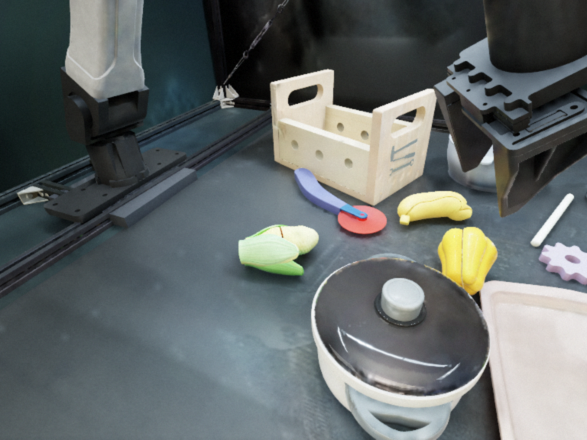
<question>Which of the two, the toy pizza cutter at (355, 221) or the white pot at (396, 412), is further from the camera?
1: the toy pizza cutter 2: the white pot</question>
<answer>1</answer>
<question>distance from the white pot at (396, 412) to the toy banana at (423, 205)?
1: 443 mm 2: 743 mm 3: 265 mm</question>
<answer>3</answer>
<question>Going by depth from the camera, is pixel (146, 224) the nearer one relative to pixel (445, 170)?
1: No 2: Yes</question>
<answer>2</answer>
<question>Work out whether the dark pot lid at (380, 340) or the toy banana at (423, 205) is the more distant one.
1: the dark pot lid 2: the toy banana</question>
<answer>2</answer>
